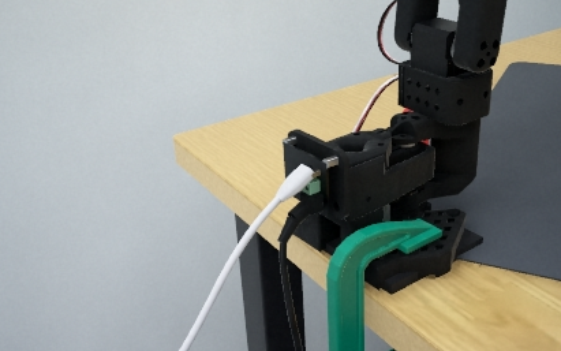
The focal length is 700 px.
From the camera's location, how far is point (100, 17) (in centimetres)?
77.3

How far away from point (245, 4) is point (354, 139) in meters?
0.49

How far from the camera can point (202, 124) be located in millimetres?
892

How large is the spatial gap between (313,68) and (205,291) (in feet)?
1.14

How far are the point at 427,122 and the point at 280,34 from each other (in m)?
0.51

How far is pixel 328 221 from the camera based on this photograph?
43.4cm

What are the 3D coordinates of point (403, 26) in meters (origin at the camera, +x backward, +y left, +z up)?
(-0.435, -0.076, 0.092)

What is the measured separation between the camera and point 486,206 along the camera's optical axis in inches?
18.81

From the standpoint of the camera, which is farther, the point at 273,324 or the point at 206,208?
the point at 206,208

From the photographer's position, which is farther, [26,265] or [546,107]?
[26,265]

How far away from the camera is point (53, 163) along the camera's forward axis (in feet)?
2.64

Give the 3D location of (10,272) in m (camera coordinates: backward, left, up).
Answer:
(-0.823, 0.319, -0.114)

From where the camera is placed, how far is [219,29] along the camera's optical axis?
0.86m

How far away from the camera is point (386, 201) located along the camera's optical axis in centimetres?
41.2

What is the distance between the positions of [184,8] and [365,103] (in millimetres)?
275

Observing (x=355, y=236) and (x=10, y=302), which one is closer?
(x=355, y=236)

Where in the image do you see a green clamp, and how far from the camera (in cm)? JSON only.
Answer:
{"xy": [346, 307], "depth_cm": 39.8}

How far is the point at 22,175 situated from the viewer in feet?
2.59
